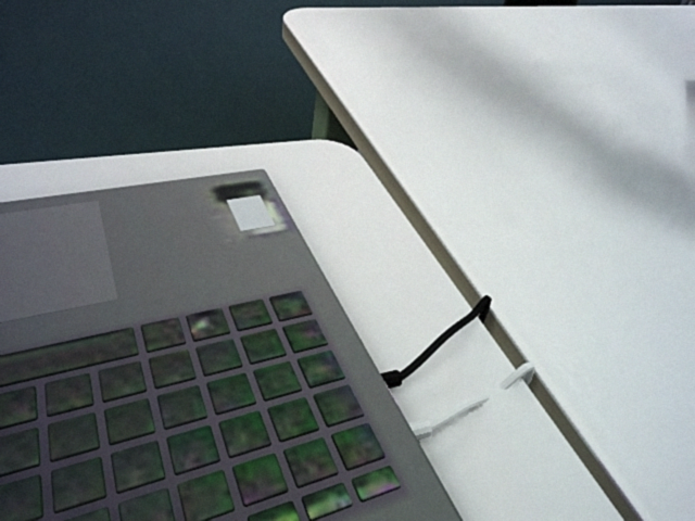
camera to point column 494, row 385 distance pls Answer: 26.3 centimeters.
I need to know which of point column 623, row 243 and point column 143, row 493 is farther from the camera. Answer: Point column 623, row 243.
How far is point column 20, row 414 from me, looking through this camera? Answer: 20.7 centimeters.
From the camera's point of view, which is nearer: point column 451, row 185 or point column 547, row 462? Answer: Point column 547, row 462.
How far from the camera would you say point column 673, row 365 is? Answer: 28.7 centimeters.
